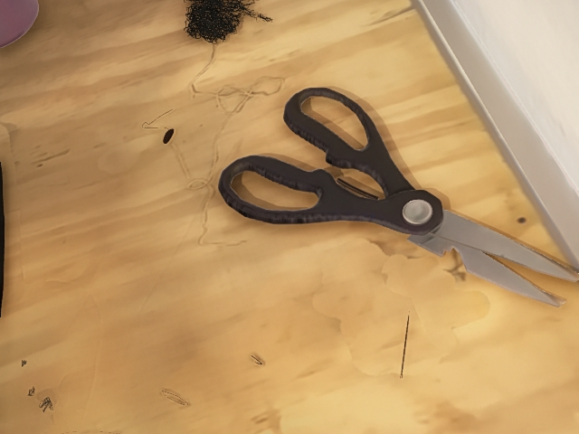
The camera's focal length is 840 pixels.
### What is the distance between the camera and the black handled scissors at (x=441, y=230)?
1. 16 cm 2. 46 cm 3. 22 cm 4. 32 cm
2. 46 cm

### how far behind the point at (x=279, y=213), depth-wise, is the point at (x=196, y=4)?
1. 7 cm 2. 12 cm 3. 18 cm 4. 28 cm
2. 12 cm

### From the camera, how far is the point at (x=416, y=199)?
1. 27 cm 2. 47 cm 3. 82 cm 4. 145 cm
2. 47 cm

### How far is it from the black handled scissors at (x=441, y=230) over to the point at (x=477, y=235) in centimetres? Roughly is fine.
2 cm

